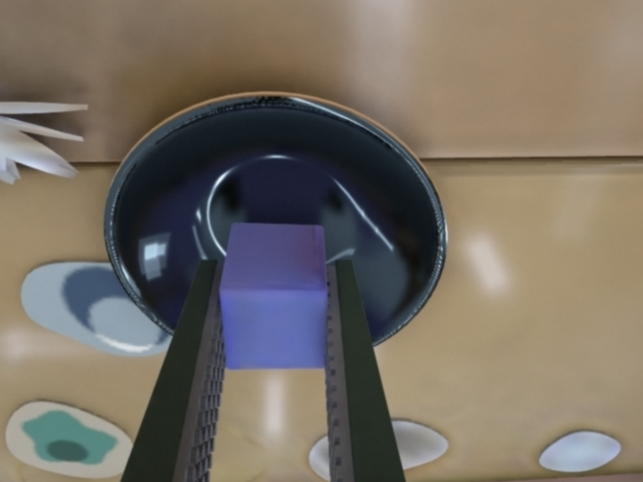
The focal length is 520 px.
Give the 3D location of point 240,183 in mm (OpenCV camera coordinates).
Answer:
(-26, -18, 163)

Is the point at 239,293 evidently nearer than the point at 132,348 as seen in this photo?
Yes

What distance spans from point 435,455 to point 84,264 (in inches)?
7.44

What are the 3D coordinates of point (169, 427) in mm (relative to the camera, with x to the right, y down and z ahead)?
(-30, 36, 100)

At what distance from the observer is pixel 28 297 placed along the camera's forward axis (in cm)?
19.2

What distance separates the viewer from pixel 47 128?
0.152 m

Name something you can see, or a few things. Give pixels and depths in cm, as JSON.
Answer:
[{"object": "white sticker", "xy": [602, 449], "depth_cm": 26.2}, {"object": "teal cream sticker", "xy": [70, 446], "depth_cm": 25.0}, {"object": "purple cube", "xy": [261, 266], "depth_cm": 13.4}]

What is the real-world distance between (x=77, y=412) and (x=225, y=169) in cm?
15.0

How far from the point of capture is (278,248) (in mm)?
141

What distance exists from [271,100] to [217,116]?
0.048 feet

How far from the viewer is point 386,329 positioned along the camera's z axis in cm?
17.6

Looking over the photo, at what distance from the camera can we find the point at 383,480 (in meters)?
0.093

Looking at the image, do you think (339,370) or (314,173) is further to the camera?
(314,173)

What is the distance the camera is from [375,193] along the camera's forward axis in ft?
0.527

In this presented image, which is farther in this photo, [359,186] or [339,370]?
[359,186]

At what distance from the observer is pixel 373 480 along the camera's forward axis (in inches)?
3.67

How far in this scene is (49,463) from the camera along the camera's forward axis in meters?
0.258

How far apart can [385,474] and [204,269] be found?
7.1cm
